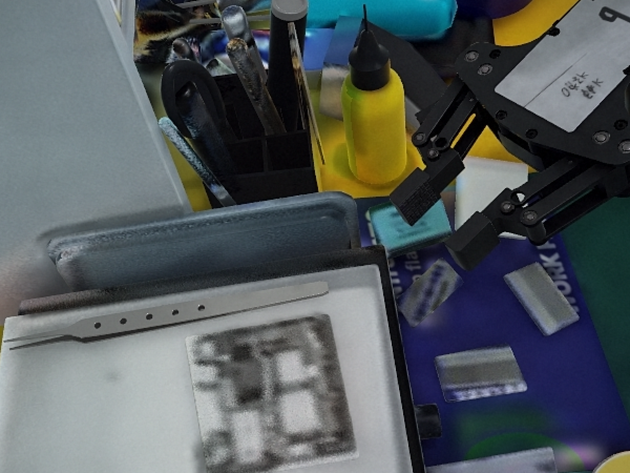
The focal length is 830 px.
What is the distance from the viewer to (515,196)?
328mm

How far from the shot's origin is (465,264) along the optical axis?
33.3 cm

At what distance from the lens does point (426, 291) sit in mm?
437

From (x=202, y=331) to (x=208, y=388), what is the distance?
0.030 meters

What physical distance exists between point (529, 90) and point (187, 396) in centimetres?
19.5

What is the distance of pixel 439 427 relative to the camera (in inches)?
14.87

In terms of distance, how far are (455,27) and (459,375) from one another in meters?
0.241

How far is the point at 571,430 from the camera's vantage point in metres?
0.391

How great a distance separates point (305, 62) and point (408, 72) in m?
0.066

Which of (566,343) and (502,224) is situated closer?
(502,224)

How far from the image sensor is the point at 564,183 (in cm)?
32.6

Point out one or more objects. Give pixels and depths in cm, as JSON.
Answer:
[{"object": "circuit board", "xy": [297, 381], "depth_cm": 36.1}]

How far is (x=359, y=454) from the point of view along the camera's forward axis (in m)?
0.342

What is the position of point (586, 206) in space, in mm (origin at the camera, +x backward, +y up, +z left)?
(-328, 12, -104)

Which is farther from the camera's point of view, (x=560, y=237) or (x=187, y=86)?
(x=560, y=237)

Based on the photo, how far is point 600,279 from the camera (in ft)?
1.429

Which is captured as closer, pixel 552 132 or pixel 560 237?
pixel 552 132

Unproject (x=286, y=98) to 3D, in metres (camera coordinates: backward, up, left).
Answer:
(-0.437, 0.073, 0.015)
